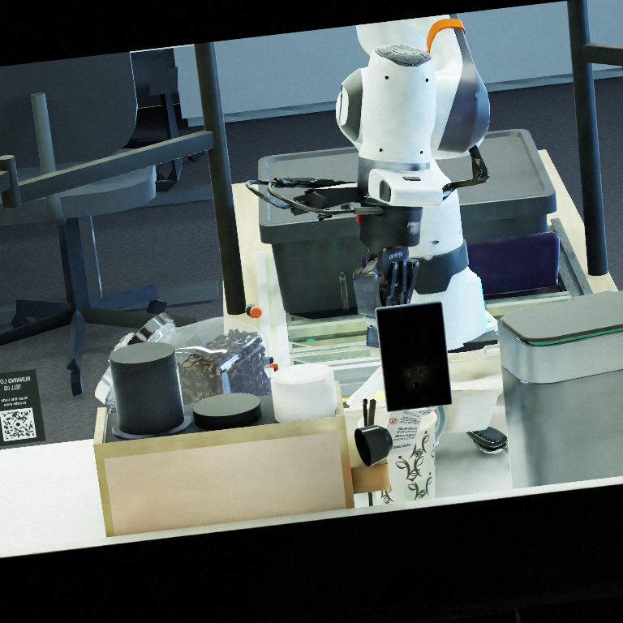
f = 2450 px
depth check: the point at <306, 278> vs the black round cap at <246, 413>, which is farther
the point at <306, 278>
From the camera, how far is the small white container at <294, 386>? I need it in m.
approximately 2.5 m
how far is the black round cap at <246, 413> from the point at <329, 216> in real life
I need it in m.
approximately 0.5 m
